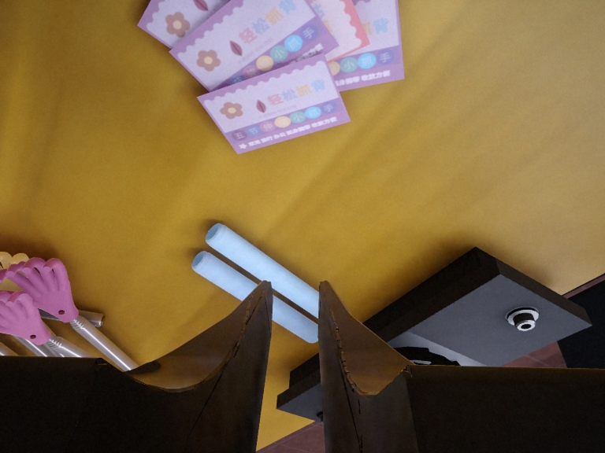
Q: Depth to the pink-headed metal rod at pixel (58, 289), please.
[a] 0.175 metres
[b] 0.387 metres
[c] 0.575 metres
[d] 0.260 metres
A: d
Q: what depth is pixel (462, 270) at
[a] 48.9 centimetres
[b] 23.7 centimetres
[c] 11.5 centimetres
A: b
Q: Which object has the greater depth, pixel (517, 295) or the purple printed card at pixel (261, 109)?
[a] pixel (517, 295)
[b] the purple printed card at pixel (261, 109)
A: a
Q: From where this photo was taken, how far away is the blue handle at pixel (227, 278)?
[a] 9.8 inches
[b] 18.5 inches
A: a
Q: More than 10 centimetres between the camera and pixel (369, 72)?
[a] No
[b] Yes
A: b
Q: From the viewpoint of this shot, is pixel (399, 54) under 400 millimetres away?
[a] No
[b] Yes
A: b
